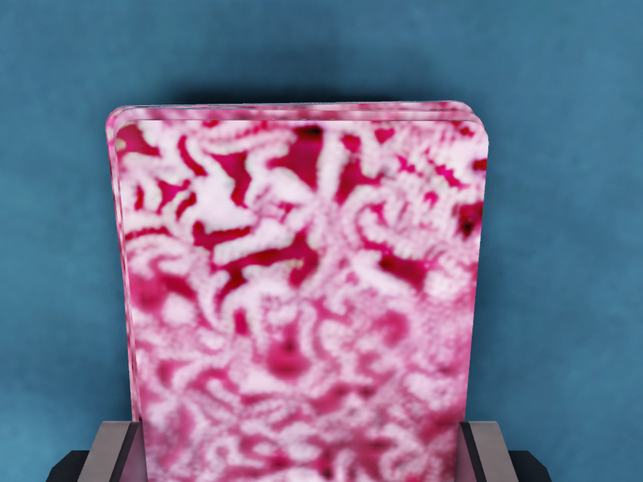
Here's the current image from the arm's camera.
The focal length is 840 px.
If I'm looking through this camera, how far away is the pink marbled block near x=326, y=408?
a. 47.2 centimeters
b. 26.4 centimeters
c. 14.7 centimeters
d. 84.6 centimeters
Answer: c. 14.7 centimeters
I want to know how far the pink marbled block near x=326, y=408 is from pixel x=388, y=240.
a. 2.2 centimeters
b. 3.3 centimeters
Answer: b. 3.3 centimeters
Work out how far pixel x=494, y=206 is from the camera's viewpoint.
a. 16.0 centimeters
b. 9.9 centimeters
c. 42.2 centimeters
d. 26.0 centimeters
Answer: a. 16.0 centimeters
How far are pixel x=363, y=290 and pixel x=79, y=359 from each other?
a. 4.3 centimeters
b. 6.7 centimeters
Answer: b. 6.7 centimeters
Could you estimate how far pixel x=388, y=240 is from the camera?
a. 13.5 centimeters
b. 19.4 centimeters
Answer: a. 13.5 centimeters
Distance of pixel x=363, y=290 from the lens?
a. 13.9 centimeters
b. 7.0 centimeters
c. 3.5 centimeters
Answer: a. 13.9 centimeters
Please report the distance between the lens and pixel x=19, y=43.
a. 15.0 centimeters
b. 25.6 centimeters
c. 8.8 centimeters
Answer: a. 15.0 centimeters
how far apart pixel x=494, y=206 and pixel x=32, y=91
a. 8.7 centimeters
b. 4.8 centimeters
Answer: a. 8.7 centimeters
